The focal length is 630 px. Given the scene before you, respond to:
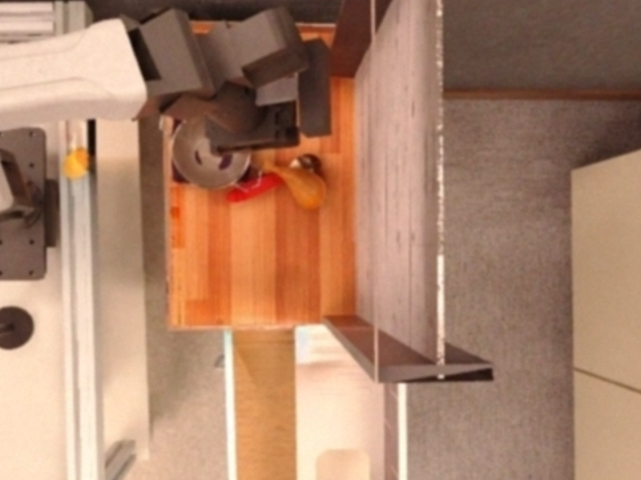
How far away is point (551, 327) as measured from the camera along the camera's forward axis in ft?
4.796

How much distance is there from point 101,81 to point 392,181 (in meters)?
0.279

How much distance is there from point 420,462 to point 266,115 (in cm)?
104.5

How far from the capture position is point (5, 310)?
852 mm

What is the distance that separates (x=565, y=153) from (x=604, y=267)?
322mm

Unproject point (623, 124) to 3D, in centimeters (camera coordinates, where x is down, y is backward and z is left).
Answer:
(-27.1, -149.3, -71.1)

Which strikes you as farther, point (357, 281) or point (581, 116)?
point (581, 116)

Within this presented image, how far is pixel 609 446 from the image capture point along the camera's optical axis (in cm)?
126.4

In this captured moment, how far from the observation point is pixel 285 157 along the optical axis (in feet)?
2.818

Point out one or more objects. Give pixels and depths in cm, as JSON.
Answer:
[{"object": "silver metal kadai", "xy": [206, 178], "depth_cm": 82.8}]

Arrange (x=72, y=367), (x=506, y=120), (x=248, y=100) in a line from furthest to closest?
(x=506, y=120) → (x=72, y=367) → (x=248, y=100)

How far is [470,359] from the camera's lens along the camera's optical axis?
0.463m

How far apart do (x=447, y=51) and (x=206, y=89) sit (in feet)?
2.463

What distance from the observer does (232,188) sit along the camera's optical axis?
2.794ft

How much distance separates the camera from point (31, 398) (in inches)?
33.95

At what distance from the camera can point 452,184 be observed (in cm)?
145.4

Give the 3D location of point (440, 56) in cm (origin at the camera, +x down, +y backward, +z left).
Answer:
(-13.1, -45.3, -8.6)

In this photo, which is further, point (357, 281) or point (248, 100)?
point (357, 281)
